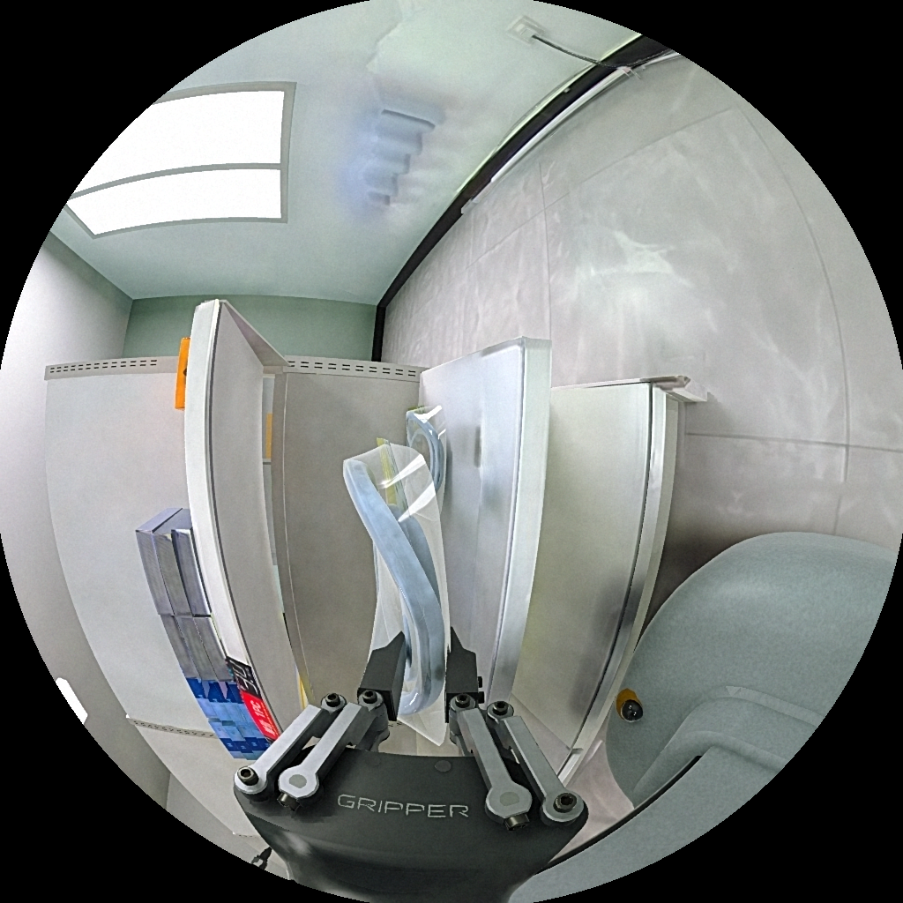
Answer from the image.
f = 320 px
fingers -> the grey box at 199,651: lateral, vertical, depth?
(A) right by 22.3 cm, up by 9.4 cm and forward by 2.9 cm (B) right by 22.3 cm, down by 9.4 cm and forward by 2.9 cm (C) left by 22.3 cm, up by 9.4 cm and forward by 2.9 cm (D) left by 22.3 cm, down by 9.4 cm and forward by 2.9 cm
D
